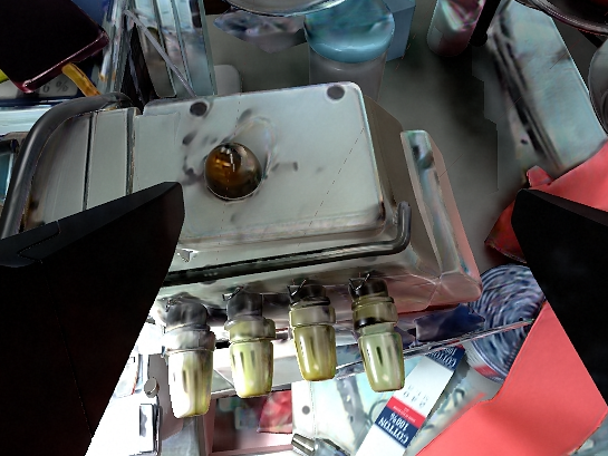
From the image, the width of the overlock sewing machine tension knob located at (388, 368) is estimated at 0.02 m.
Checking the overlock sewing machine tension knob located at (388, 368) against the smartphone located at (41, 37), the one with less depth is the overlock sewing machine tension knob.
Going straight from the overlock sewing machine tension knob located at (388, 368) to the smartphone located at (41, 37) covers 0.35 m.
